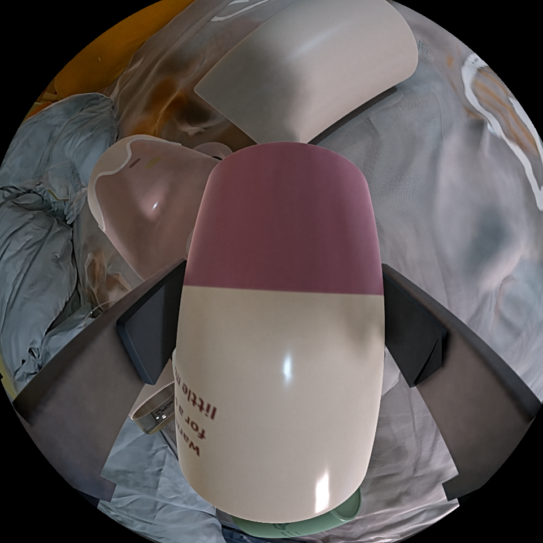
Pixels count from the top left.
1. How far is the off-white mug at (321, 53) from where the picture was taken? Use cm.
About 4.9 cm
2. Work out how far the surface at (349, 293) is from the camera's viewpoint. Use cm.
About 4.0 cm
3. distance from camera to the surface at (229, 113)? Use cm.
About 6.9 cm
